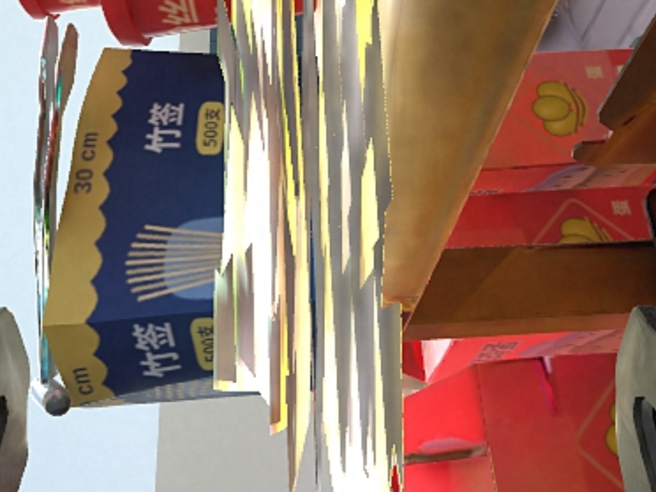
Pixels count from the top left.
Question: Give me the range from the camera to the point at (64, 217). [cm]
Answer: Around 38.3cm.

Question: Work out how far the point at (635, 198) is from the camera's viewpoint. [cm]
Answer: Around 71.5cm.

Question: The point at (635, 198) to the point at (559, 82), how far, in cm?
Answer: Around 14.6cm.

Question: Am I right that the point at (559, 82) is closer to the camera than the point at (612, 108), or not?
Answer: No.

